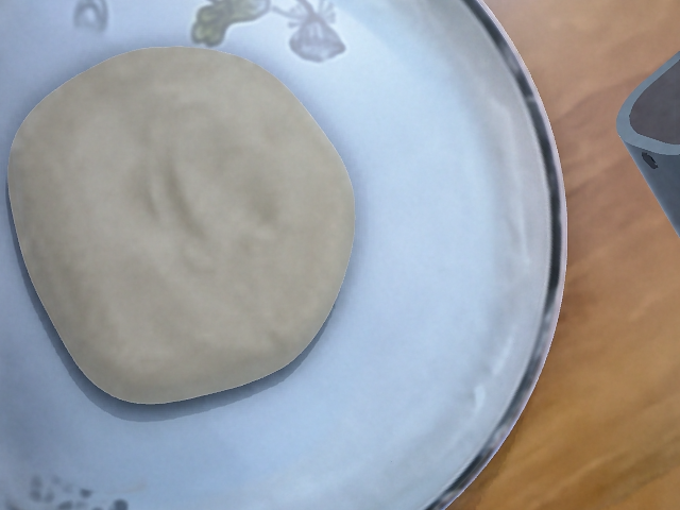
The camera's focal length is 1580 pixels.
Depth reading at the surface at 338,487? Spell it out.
seven hundred eleven millimetres
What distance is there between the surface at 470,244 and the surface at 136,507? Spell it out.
one hundred ninety-four millimetres
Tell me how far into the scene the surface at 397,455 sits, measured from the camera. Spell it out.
seven hundred fifteen millimetres
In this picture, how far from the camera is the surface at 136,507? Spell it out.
seven hundred three millimetres
